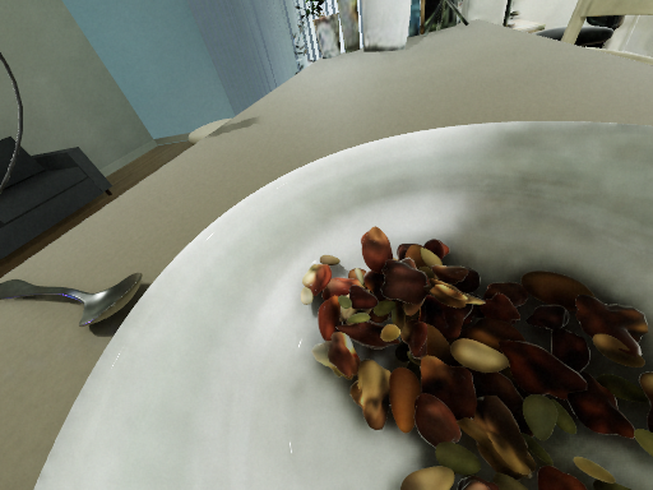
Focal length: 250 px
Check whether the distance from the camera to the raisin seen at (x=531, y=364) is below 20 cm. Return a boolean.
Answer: True
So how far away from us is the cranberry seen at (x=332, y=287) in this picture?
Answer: 10.6 cm
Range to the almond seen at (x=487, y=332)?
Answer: 9.0 cm
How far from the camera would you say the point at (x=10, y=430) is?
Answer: 12.3 cm
